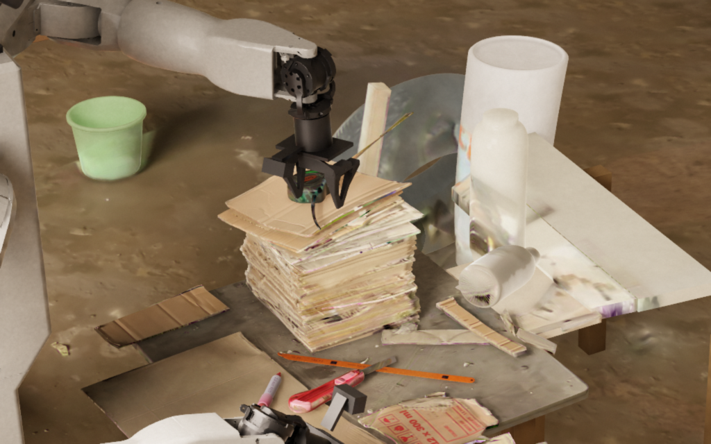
What's the camera's distance to the cardboard scrap at (462, 337)? Round it. Spell it out.
three hundred twenty-three centimetres

How much farther off is the green bucket at (119, 142) than the red utility knife at (317, 400)? Round it. Spell it out.
one hundred sixty-three centimetres

distance camera the surface at (126, 336)
Round it. Spell it out.
three hundred twenty-six centimetres

How far is it from the surface at (251, 51) over to the translucent whitish container at (487, 233)? Round it. Spell it out.
sixty centimetres

